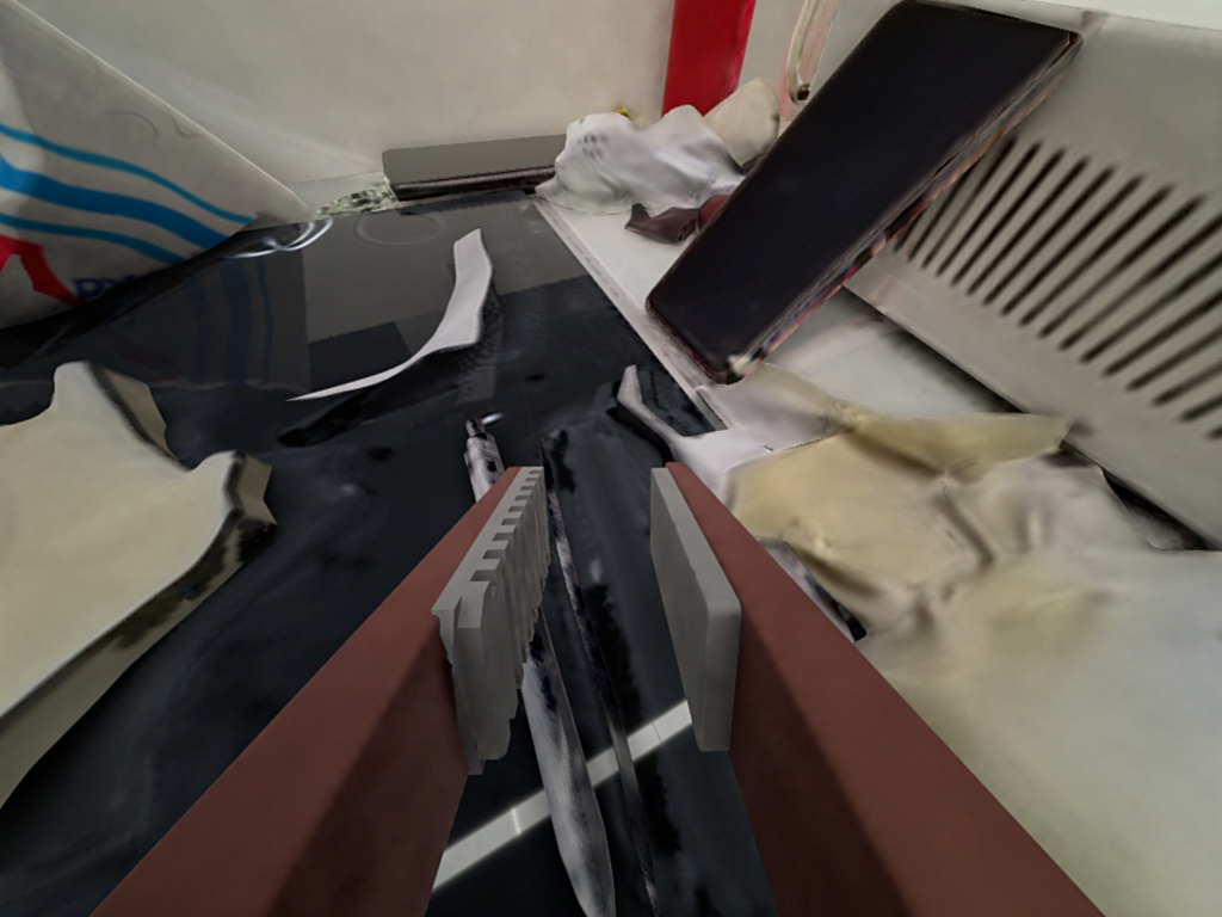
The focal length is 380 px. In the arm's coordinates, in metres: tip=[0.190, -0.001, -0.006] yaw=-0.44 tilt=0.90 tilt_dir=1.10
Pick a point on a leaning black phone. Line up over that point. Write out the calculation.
Leaning black phone: at (890, 96)
Going straight down, the gripper lands at: (597, 589)
Gap right in the picture ≈ 0.118 m
Gap up in the picture ≈ 0.166 m
Picture right, in the arm's axes = (cos(yaw), sin(yaw)) = (cos(-0.44), sin(-0.44)) = (0.905, -0.426)
Picture up, in the arm's axes = (-sin(yaw), cos(yaw)) = (0.426, 0.905)
Move = gap right · picture right + gap up · picture up = 0.118 · (0.905, -0.426) + 0.166 · (0.426, 0.905) = (0.178, 0.100) m
Goal = tip + move = (0.190, -0.001) + (0.178, 0.100) = (0.368, 0.099) m
Length of the move = √(0.178² + 0.100²) = 0.204 m
Lined up already (within 0.02 m)? 0.204 ≥ 0.02, so no
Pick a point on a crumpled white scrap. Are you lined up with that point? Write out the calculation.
Crumpled white scrap: at (592, 164)
Going straight down, the gripper lands at: (597, 589)
Gap right in the picture ≈ 0.000 m
Gap up in the picture ≈ 0.289 m
Picture right, in the arm's axes = (cos(yaw), sin(yaw)) = (cos(-0.44), sin(-0.44)) = (0.905, -0.426)
Picture up, in the arm's axes = (-sin(yaw), cos(yaw)) = (0.426, 0.905)
Move = gap right · picture right + gap up · picture up = 0.000 · (0.905, -0.426) + 0.289 · (0.426, 0.905) = (0.123, 0.262) m
Goal = tip + move = (0.190, -0.001) + (0.123, 0.262) = (0.313, 0.261) m
Length of the move = √(0.123² + 0.262²) = 0.289 m
Lined up (within 0.02 m)? 0.289 ≥ 0.02, so no
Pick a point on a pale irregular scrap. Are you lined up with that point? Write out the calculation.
Pale irregular scrap: at (709, 460)
Going straight down, the gripper lands at: (597, 589)
Gap right in the picture ≈ 0.043 m
Gap up in the picture ≈ 0.047 m
Picture right, in the arm's axes = (cos(yaw), sin(yaw)) = (cos(-0.44), sin(-0.44)) = (0.905, -0.426)
Picture up, in the arm's axes = (-sin(yaw), cos(yaw)) = (0.426, 0.905)
Move = gap right · picture right + gap up · picture up = 0.043 · (0.905, -0.426) + 0.047 · (0.426, 0.905) = (0.059, 0.024) m
Goal = tip + move = (0.190, -0.001) + (0.059, 0.024) = (0.249, 0.023) m
Length of the move = √(0.059² + 0.024²) = 0.064 m
Lined up (within 0.02 m)? 0.064 ≥ 0.02, so no
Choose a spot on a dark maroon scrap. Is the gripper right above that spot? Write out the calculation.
Dark maroon scrap: at (662, 229)
Going straight down, the gripper lands at: (597, 589)
Gap right in the picture ≈ 0.048 m
Gap up in the picture ≈ 0.243 m
Picture right, in the arm's axes = (cos(yaw), sin(yaw)) = (cos(-0.44), sin(-0.44)) = (0.905, -0.426)
Picture up, in the arm's axes = (-sin(yaw), cos(yaw)) = (0.426, 0.905)
Move = gap right · picture right + gap up · picture up = 0.048 · (0.905, -0.426) + 0.243 · (0.426, 0.905) = (0.147, 0.199) m
Goal = tip + move = (0.190, -0.001) + (0.147, 0.199) = (0.337, 0.198) m
Length of the move = √(0.147² + 0.199²) = 0.247 m
Lined up (within 0.02 m)? 0.247 ≥ 0.02, so no
